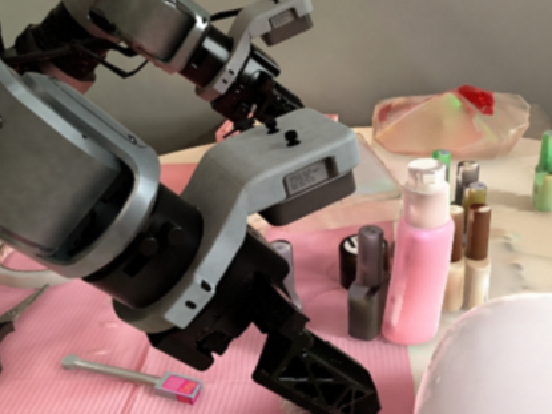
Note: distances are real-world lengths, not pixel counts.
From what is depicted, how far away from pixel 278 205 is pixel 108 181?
2.69 inches

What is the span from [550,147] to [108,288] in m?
0.426

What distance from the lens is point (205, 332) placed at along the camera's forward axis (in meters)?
0.278

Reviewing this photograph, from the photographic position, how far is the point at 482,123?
68.6 cm

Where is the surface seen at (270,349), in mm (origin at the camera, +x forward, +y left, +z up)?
(270, 2, -56)

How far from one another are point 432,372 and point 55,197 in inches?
6.28

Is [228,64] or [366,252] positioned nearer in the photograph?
[366,252]

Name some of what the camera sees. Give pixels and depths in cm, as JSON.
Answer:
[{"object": "pink bottle", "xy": [427, 246], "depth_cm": 39.7}, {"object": "clear plastic bag", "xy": [451, 120], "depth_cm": 69.7}]

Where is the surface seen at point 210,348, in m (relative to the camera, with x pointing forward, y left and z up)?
(0.286, 0.027, -0.059)

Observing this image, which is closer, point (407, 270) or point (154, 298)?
point (154, 298)

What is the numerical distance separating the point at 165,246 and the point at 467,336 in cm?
12.4

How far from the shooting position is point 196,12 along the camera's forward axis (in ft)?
1.803

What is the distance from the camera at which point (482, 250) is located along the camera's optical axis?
0.448 m

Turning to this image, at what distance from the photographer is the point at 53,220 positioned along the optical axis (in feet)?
0.775

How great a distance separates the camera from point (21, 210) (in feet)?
0.746

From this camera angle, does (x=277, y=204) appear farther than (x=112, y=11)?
No

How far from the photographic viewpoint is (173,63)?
55.7cm

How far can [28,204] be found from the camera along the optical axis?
0.228 m
